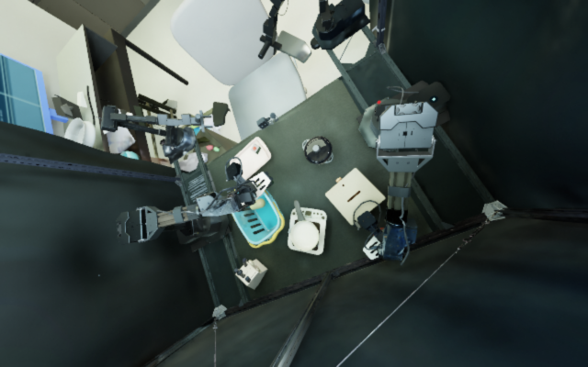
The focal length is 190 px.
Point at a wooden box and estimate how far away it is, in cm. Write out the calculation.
Pixel: (364, 189)
Opposite edges: (338, 209), (370, 181)
Size in the image = sqrt((370 - 338)**2 + (209 - 181)**2) = 43 px
True size ~ 14.6 cm
Distance from the camera = focal length * true size / size in the image = 190 * 14.6 / 43 = 64.5 cm
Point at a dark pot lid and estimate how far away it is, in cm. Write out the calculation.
Pixel: (321, 152)
Opposite edges: (318, 135), (318, 164)
Size in the image = 164 - 135 = 29 px
True size ~ 11.8 cm
Distance from the camera = focal length * true size / size in the image = 190 * 11.8 / 29 = 77.3 cm
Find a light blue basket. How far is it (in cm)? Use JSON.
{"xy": [274, 218], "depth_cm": 89.7}
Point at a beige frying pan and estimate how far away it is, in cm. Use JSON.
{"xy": [303, 233], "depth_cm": 80.3}
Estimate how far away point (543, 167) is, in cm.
40.5
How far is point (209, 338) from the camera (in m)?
0.706
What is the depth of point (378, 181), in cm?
75.6
